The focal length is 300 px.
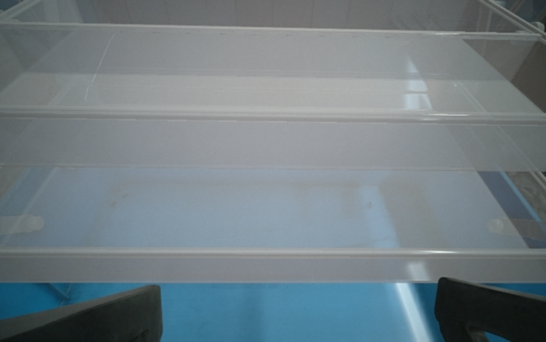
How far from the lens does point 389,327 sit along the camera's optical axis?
0.176 meters

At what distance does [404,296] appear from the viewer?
0.188 meters

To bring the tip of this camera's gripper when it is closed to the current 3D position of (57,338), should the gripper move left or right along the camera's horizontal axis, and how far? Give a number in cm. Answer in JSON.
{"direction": "left", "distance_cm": 4.3}

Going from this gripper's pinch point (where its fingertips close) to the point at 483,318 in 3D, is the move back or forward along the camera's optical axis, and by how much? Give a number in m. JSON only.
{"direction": "back", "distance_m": 0.020}

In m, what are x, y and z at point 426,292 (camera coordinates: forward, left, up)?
(0.191, -0.097, -0.077)

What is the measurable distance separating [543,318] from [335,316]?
0.449 ft

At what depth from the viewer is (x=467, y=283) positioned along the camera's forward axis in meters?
0.078

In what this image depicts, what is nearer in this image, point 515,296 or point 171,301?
point 515,296

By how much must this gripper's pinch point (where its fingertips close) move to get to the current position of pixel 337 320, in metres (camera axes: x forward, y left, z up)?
(0.087, -0.031, -0.048)

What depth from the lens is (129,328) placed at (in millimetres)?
70

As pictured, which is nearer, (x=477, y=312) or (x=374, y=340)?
(x=477, y=312)

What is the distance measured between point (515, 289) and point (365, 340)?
0.268ft

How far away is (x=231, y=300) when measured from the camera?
184mm

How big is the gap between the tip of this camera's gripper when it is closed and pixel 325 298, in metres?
0.106

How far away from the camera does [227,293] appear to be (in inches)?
7.37

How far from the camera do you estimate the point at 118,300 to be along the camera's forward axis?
0.221ft

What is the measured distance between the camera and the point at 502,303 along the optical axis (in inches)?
2.60

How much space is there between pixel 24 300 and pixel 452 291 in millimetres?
195

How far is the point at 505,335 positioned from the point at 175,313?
164 mm

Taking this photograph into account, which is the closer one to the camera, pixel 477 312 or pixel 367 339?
pixel 477 312

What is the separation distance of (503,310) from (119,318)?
3.31 inches

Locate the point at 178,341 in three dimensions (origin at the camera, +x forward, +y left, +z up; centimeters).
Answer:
(16.8, 5.3, -9.5)

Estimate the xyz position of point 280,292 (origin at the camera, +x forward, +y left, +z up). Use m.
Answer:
(0.188, -0.005, -0.076)

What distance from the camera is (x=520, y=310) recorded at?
0.061 meters
